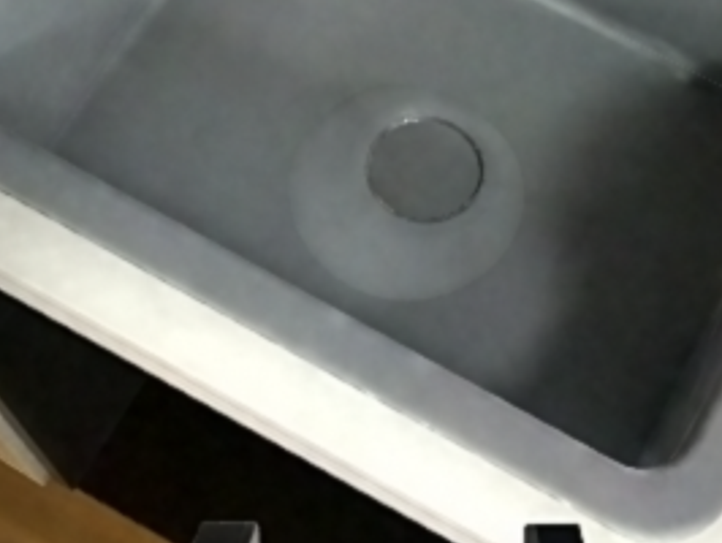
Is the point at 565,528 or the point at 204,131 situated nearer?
the point at 565,528

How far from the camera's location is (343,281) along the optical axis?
495 mm

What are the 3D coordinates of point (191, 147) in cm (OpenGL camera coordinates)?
(-5.3, 3.9, -51.1)

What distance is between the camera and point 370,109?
514mm

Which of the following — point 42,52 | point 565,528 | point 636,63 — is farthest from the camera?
point 636,63

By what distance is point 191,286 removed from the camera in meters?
0.418

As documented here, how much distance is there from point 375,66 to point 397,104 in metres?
0.016

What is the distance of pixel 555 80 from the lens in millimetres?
518

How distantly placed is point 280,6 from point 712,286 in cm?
16.6

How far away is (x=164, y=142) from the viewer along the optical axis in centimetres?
51.2

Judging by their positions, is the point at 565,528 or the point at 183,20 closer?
the point at 565,528

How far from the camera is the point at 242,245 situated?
1.638ft

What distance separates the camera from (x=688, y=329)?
1.599 feet

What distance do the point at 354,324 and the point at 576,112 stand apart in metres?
0.138

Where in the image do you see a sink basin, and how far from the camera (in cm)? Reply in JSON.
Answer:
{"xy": [196, 69], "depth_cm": 52.1}

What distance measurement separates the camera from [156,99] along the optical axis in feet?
1.697

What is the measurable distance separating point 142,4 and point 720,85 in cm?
18.8

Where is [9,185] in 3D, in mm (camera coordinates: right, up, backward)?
(-92, 22, -428)
